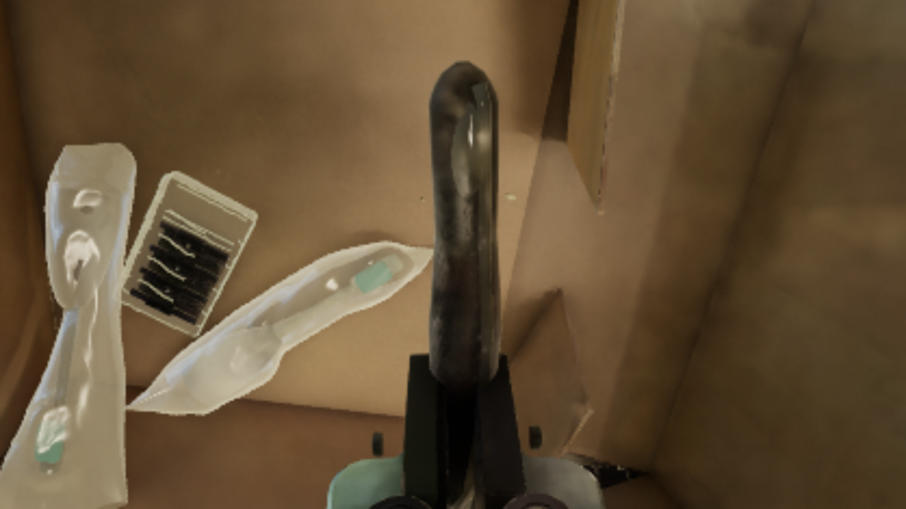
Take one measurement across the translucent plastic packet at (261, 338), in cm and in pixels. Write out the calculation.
True size ≈ 15.4 cm
Edge pixels: (156, 411), (398, 244)
Apparent size = √((398 − 156)² + (411 − 244)²) = 294 px
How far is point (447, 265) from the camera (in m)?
0.123
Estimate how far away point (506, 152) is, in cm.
34.4
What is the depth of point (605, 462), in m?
0.412
